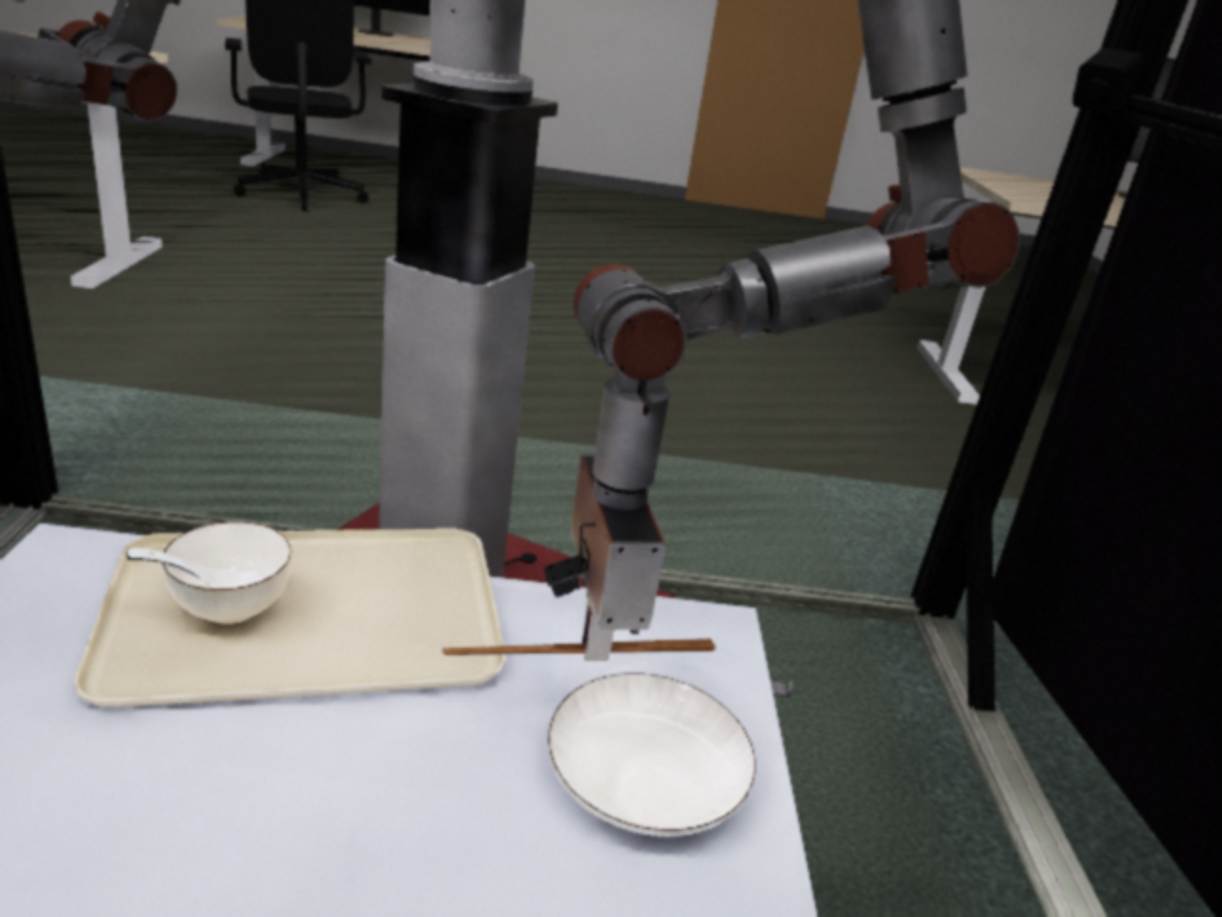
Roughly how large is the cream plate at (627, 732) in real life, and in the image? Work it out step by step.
Real size: about 18.2 cm
Opposite edges: (550, 729), (754, 780)
Size in pixels = sqrt((754 - 550)^2 + (780 - 729)^2) = 210 px
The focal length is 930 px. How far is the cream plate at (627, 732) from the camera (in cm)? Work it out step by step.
Distance = focal length * real size / size in pixels = 930 * 18.2 / 210 = 80.6 cm
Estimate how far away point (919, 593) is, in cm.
212.1
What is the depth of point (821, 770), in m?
1.694
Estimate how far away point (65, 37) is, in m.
1.169
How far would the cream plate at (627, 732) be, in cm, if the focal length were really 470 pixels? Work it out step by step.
Distance = focal length * real size / size in pixels = 470 * 18.2 / 210 = 40.7 cm
